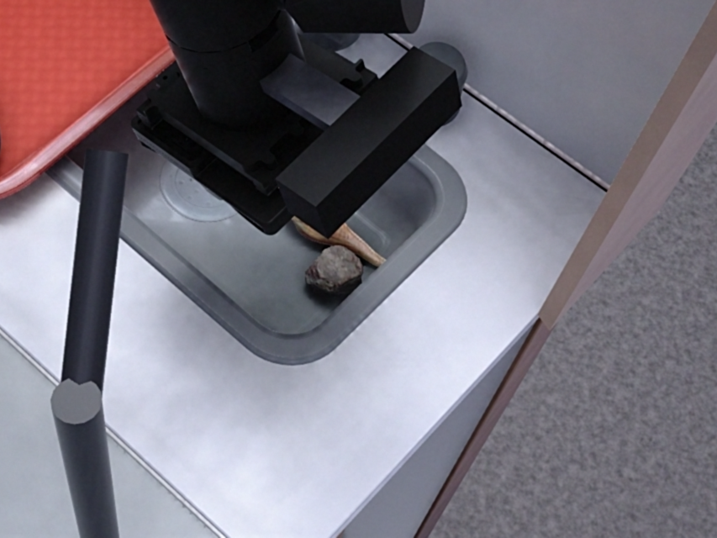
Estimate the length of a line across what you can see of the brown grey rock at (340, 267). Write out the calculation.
True size: about 3.4 cm
Opposite edges: (316, 292), (354, 254)
Apparent size = sqrt((354 - 316)^2 + (292 - 254)^2) = 54 px
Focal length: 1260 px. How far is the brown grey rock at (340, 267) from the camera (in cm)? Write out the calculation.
Depth = focal length * true size / apparent size = 1260 * 3.4 / 54 = 79.3 cm
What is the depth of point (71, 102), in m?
0.773
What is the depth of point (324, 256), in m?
0.798
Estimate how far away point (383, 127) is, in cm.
54.6
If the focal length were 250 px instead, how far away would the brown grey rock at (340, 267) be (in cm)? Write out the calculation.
Depth = focal length * true size / apparent size = 250 * 3.4 / 54 = 15.7 cm
